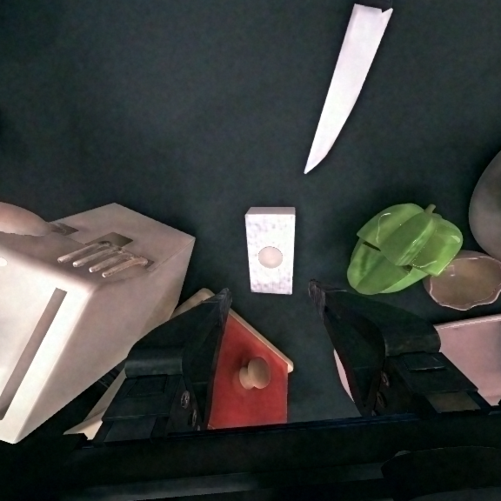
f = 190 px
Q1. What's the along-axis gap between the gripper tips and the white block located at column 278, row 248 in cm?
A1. Approx. 1.3 cm.

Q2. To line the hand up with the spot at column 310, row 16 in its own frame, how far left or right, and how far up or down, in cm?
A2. Move 2.1 cm to the right and 15.9 cm up.

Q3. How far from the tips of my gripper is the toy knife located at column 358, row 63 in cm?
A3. I'd put it at 14.5 cm.

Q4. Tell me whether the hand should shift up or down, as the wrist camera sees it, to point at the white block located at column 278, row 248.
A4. Up.

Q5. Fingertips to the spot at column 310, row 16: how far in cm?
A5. 16.3 cm, roughly.

